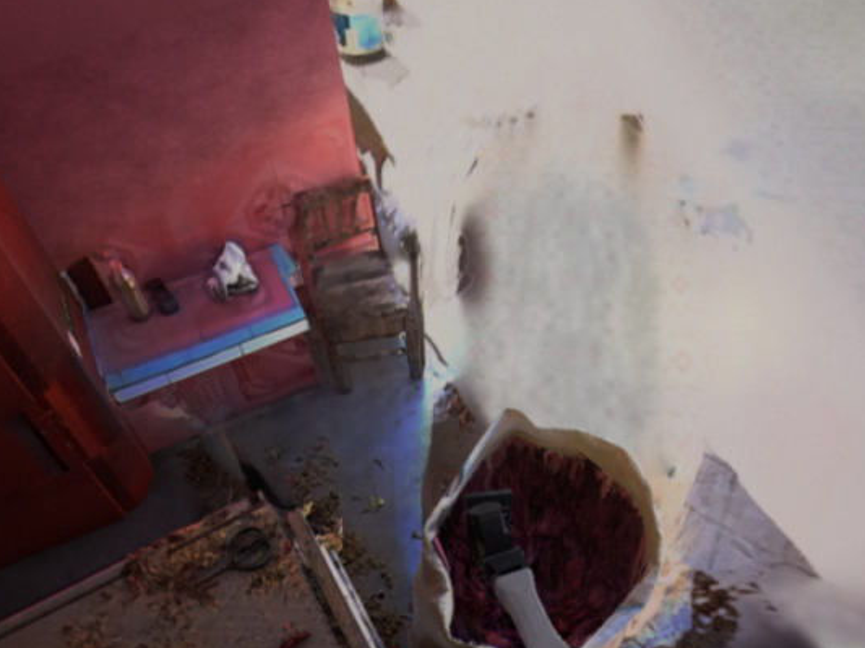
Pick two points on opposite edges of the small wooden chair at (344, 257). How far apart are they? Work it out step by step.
Actual size: about 55.9 cm
Edges: (324, 193), (376, 360)
Size in the image = sqrt((376 - 324)^2 + (360 - 193)^2) = 175 px
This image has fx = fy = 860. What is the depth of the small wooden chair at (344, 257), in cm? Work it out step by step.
Depth = focal length * actual size / size in the image = 860 * 55.9 / 175 = 274.7 cm
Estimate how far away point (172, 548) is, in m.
1.991
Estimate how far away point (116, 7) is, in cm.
207.6
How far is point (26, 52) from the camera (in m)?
2.058
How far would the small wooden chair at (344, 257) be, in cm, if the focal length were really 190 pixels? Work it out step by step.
Depth = focal length * actual size / size in the image = 190 * 55.9 / 175 = 60.7 cm
